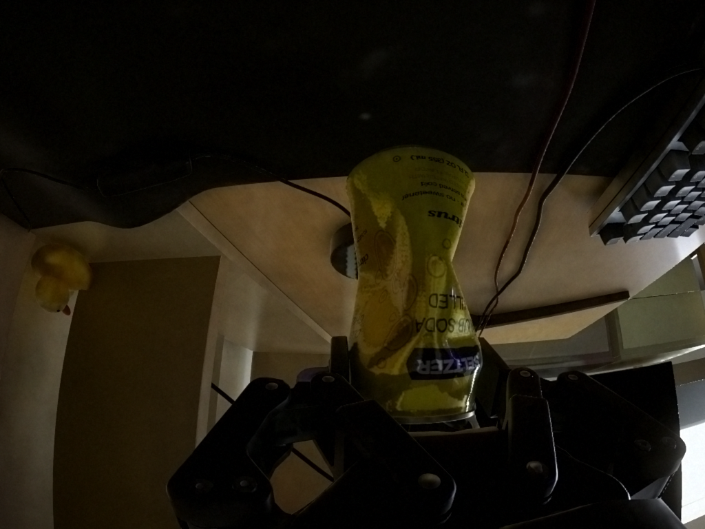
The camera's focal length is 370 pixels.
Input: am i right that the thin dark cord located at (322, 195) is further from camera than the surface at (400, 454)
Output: yep
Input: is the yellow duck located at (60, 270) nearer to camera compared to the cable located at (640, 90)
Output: nope
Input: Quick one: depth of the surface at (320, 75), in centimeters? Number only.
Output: 17
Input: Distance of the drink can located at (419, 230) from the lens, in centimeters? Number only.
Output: 13
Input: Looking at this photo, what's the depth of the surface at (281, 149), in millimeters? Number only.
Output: 231
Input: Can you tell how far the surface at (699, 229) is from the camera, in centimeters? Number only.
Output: 29
